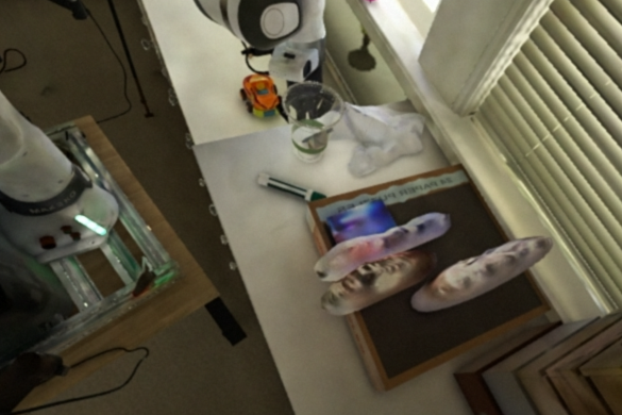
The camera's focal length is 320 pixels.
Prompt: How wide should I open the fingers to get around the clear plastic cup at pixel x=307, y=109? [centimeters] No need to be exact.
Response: 9 cm

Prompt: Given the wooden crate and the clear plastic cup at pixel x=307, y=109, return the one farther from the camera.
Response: The clear plastic cup

